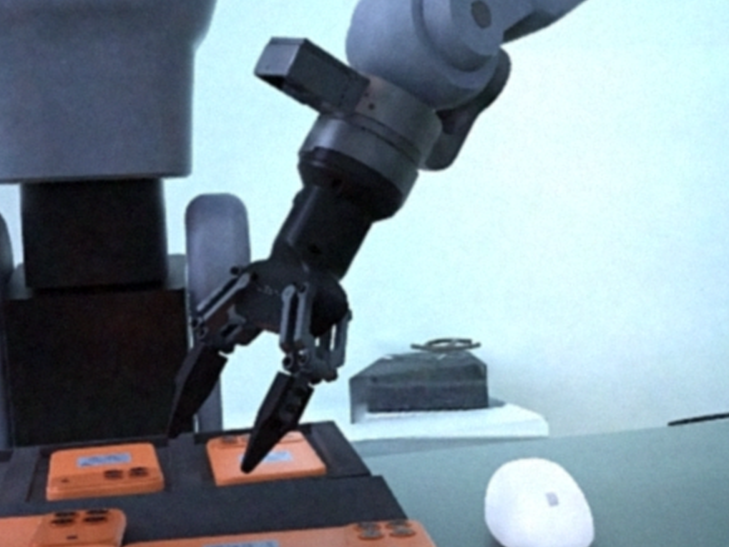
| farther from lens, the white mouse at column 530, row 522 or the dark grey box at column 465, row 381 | the dark grey box |
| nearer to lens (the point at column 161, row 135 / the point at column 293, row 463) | the point at column 293, row 463 |
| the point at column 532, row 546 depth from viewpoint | 77.5 cm |
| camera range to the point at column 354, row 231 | 83.7 cm |
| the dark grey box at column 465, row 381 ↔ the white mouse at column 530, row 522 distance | 128.9 cm |
